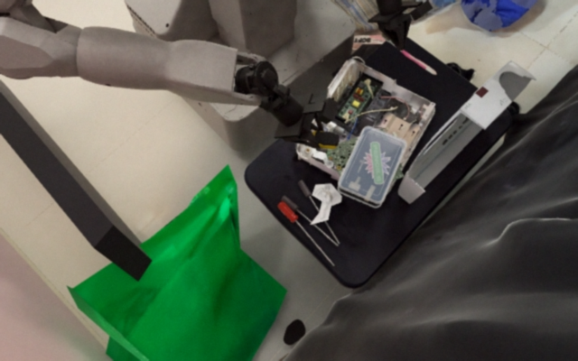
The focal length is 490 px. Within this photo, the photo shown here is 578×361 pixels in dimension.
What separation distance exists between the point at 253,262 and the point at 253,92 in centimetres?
55.1

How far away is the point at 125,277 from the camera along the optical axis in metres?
1.209

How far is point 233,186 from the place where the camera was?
127.9 cm

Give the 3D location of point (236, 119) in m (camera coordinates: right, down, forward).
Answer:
(-0.143, -0.165, 1.315)

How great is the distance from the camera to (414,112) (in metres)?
1.284

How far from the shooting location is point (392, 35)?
1.194m

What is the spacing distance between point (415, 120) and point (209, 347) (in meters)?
0.780

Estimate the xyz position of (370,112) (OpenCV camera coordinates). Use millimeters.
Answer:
(202, -169, 1202)

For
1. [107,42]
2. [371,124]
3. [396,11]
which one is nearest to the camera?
[107,42]

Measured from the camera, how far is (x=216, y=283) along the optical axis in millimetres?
1271

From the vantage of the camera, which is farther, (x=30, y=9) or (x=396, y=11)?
(x=396, y=11)

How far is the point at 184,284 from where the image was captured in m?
1.241

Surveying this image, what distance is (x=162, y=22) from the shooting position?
4.258ft

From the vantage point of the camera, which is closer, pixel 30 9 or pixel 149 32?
pixel 30 9

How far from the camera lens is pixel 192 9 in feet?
4.275

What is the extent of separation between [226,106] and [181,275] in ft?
1.535

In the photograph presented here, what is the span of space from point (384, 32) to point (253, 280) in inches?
28.40
